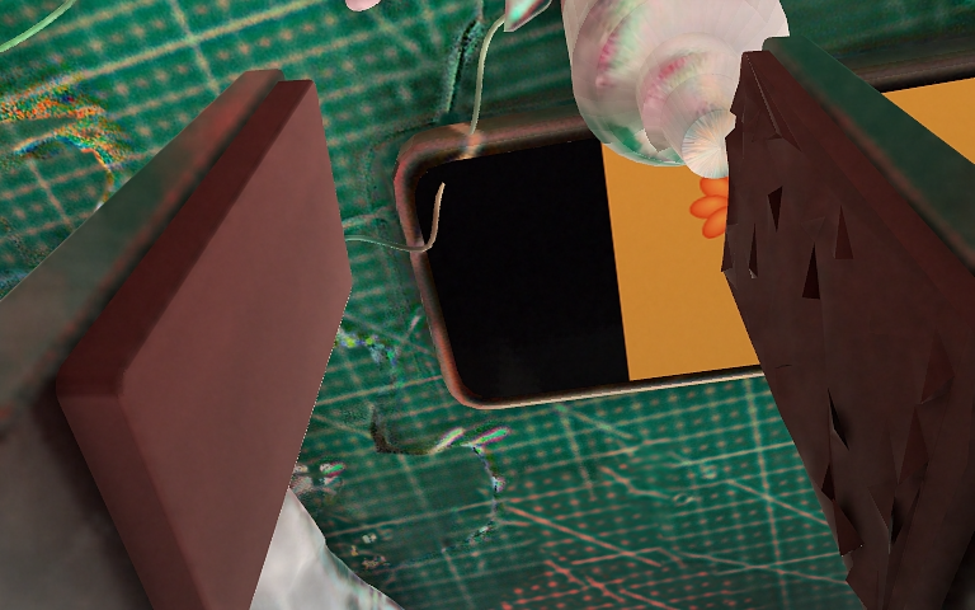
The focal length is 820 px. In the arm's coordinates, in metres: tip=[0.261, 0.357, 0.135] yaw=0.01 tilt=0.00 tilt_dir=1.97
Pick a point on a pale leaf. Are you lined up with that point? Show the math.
Pale leaf: pixel (517, 8)
Spot straight below the gripper: above the picture
Error right in the picture ≈ -0.001 m
Error up in the picture ≈ -0.008 m
Picture right, in the arm's axes = (cos(yaw), sin(yaw)) = (cos(0.01), sin(0.01)) = (1.000, 0.010)
Picture up, in the arm's axes = (-sin(yaw), cos(yaw)) = (-0.010, 1.000)
Move = error right × picture right + error up × picture up = -0.001 × (1.000, 0.010) + (-0.008) × (-0.010, 1.000) = (-0.001, -0.008) m
Target = tip + move = (0.261, 0.357) + (-0.001, -0.008) = (0.260, 0.349) m
Distance to move = √((-0.001)² + (-0.008)²) = 0.008 m
Lined up (within 0.02 m)? 0.008 < 0.02, so yes
